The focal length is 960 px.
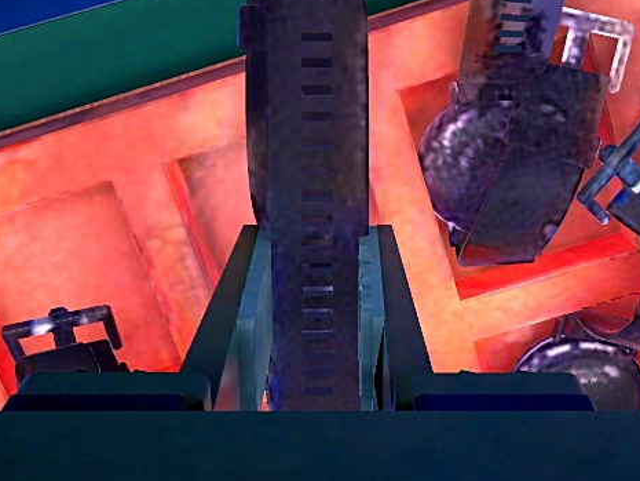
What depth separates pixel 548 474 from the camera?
0.106m

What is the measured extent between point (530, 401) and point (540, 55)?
0.140 m

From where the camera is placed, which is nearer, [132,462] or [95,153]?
[132,462]

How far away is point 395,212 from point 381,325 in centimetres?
10.9

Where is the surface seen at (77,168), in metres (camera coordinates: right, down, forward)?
(-0.067, -0.020, 0.267)

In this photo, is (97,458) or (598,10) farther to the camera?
(598,10)

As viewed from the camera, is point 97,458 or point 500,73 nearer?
point 97,458

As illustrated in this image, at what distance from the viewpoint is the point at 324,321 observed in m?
0.210

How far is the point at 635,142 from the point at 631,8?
47mm

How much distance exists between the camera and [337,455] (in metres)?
0.110

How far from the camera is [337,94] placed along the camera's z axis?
19.2 cm

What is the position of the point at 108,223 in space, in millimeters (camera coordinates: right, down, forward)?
(-63, -5, 288)

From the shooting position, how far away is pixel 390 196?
0.886 feet

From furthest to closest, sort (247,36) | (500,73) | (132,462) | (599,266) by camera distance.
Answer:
(599,266), (500,73), (247,36), (132,462)

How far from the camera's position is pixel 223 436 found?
11.4 centimetres

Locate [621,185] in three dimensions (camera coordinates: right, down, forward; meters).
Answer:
(0.086, -0.016, 0.271)

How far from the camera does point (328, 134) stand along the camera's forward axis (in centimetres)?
19.5

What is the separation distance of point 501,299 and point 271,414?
173 millimetres

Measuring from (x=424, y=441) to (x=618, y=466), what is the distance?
2.2 centimetres

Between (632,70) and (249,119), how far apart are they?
4.49 inches

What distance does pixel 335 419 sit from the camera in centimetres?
11.7

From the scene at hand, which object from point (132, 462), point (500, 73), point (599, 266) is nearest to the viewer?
point (132, 462)

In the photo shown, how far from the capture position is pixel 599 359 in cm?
29.0
